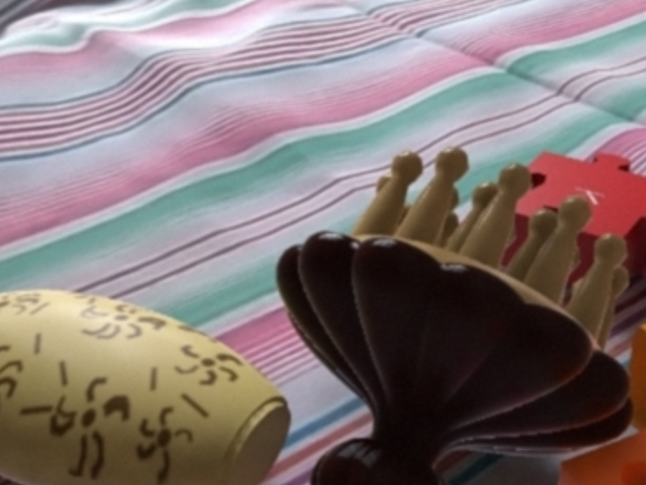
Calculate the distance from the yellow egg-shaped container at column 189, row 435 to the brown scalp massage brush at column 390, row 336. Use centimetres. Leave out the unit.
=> 4.0
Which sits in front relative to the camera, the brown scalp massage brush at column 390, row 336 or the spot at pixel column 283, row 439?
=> brown scalp massage brush at column 390, row 336
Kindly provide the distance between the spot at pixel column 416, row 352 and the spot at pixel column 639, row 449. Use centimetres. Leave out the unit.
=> 4.3
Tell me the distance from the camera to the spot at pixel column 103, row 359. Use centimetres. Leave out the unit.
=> 18.4
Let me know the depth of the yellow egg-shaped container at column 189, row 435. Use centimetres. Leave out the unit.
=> 17.4
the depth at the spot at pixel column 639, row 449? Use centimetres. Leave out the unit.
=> 16.9
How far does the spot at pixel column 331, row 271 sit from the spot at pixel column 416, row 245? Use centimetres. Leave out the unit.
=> 1.4
